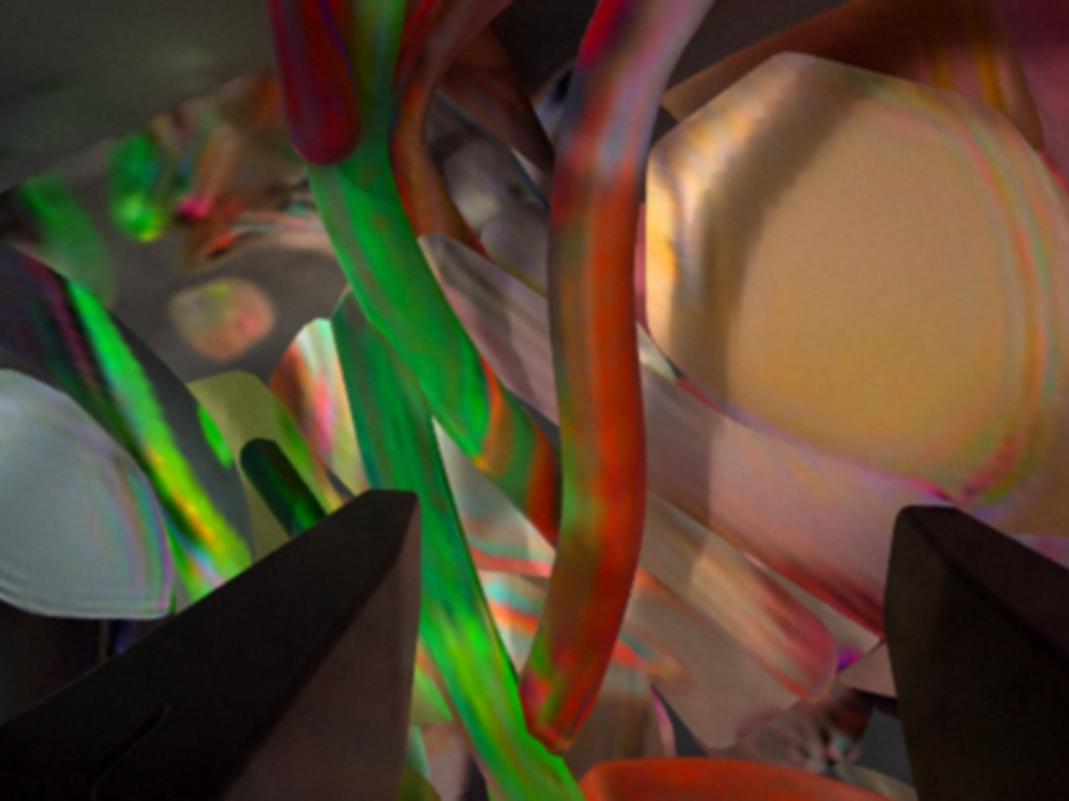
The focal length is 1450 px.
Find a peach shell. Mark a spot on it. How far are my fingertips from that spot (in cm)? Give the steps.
Where the fingertips would meet: at (653, 562), depth ≈ 11.2 cm
Peach shell: at (829, 188), depth ≈ 16.9 cm
Forward = object depth − fingertip depth = 16.9 − 11.2 = 5.7 cm
Right of the fingertips ≈ 2.6 cm
Down from the fingertips ≈ -3.7 cm
Straight-line distance = √(forward² + right² + down²) = √(5.7² + 2.6² + (-3.7)²) = 7.3 cm
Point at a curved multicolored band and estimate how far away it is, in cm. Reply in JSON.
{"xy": [185, 459], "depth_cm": 15.7}
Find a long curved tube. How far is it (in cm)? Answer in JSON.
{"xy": [626, 52], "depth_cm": 12.7}
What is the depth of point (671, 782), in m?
0.166
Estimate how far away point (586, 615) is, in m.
0.146
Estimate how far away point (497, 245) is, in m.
0.184
